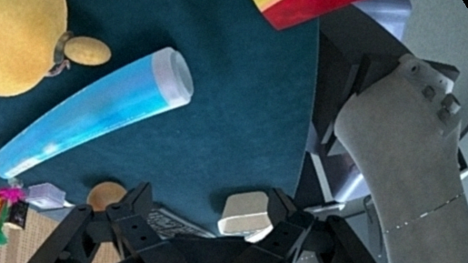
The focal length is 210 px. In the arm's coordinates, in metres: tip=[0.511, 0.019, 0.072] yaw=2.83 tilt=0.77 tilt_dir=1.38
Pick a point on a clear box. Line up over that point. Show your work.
Clear box: at (44, 192)
Going straight down, the gripper lands at: (202, 106)
Offset right in the image ~ -0.303 m
Offset up in the image ~ -0.152 m
Image right, in the arm's axes = (cos(yaw), sin(yaw)) = (cos(2.83), sin(2.83)) = (-0.952, 0.307)
Image up, in the arm's axes = (-sin(yaw), cos(yaw)) = (-0.307, -0.952)
Move = offset right * image right + offset up * image up = -0.303 * (-0.952, 0.307) + (-0.152) * (-0.307, -0.952) = (0.335, 0.052) m
Target = tip + move = (0.511, 0.019) + (0.335, 0.052) = (0.846, 0.071) m
Distance to move = sqrt(0.335**2 + 0.052**2) = 0.339 m
Lined up to begin with (within 0.02 m)? 0.339 >= 0.02, so no
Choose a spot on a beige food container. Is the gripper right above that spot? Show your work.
Beige food container: at (237, 206)
Going straight down, the gripper lands at: (202, 106)
Offset right in the image ~ 0.062 m
Offset up in the image ~ -0.227 m
Image right, in the arm's axes = (cos(yaw), sin(yaw)) = (cos(2.83), sin(2.83)) = (-0.952, 0.307)
Image up, in the arm's axes = (-sin(yaw), cos(yaw)) = (-0.307, -0.952)
Move = offset right * image right + offset up * image up = 0.062 * (-0.952, 0.307) + (-0.227) * (-0.307, -0.952) = (0.011, 0.235) m
Target = tip + move = (0.511, 0.019) + (0.011, 0.235) = (0.522, 0.254) m
Distance to move = sqrt(0.011**2 + 0.235**2) = 0.235 m
Lined up (within 0.02 m)? 0.235 >= 0.02, so no
